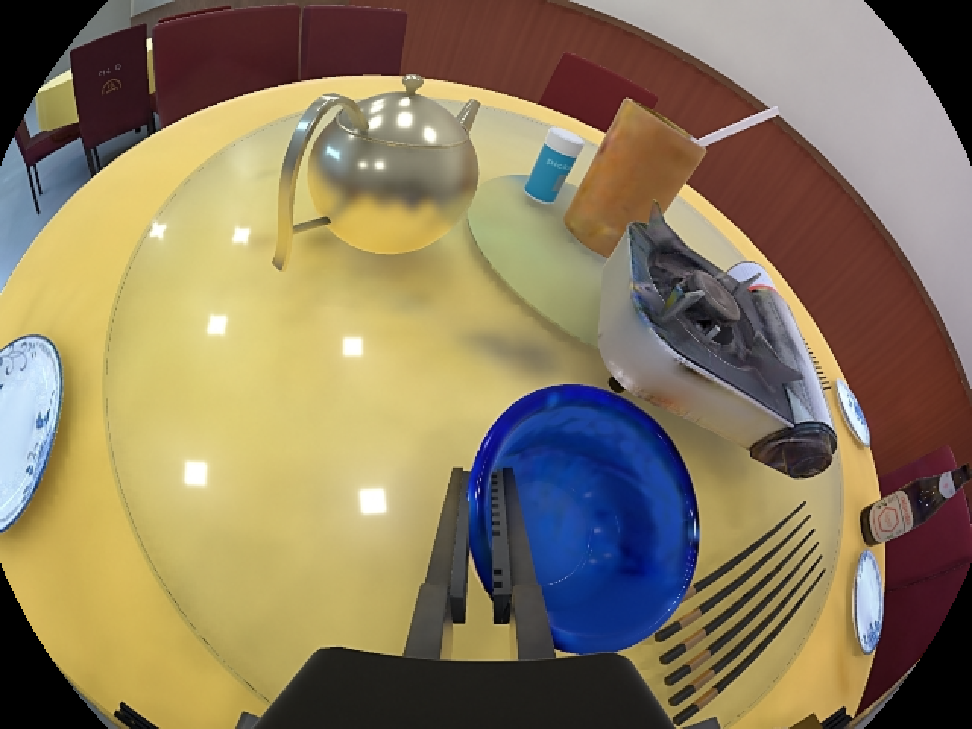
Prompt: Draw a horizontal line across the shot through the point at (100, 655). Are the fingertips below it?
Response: No.

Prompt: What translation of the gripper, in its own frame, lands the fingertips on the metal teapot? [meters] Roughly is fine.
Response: Left: 0.06 m, up: 0.13 m, forward: 0.11 m.

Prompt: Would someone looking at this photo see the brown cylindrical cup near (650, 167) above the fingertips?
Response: Yes.

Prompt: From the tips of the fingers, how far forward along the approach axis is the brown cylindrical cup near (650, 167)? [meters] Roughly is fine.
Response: 0.22 m.

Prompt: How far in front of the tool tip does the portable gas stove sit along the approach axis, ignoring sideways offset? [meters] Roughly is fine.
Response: 0.09 m.

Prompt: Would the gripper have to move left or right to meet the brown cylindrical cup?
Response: Right.

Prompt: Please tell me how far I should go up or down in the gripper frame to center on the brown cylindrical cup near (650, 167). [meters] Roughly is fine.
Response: Up: 0.18 m.

